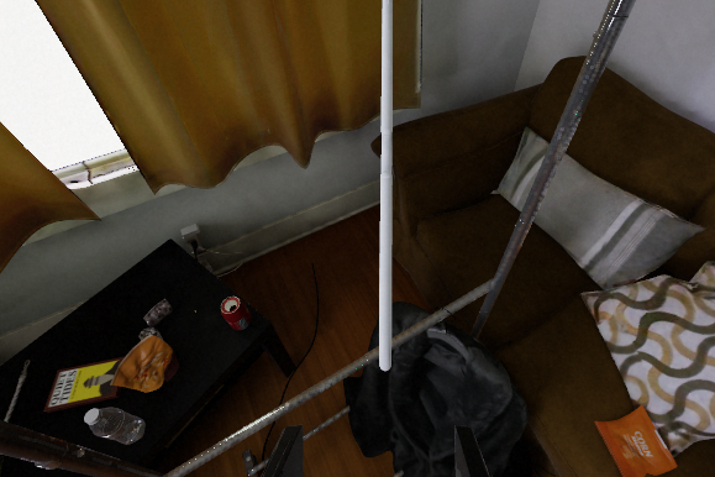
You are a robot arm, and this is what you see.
which is deeper the grey striped pillow near <630, 245> or the orange packet near <637, 439>

grey striped pillow

which is deeper the white coat hanger near <384, 291> or the wavy patterned pillow near <679, 330>

wavy patterned pillow

How wide must the gripper open to fit around the orange packet near <637, 439>? (Unit: meters) Number only.

0.127

